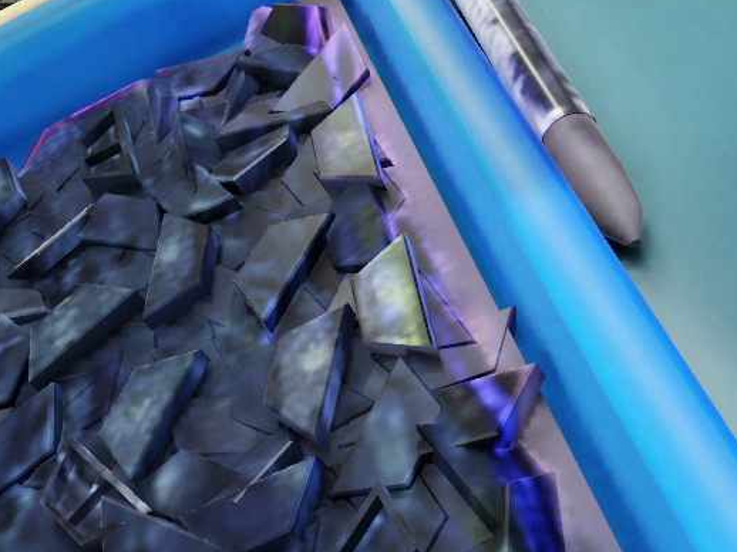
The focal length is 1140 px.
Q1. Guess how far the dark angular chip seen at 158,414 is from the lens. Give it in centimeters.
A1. 18.8 centimetres

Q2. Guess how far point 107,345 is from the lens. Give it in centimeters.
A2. 20.9 centimetres

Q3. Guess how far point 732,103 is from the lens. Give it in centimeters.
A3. 20.1 centimetres

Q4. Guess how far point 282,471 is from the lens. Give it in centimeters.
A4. 17.4 centimetres

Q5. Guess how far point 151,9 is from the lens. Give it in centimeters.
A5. 24.9 centimetres

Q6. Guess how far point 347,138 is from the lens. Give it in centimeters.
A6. 21.1 centimetres

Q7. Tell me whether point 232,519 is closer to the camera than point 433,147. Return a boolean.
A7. true

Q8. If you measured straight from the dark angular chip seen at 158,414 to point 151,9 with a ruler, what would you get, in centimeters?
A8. 10.3 centimetres

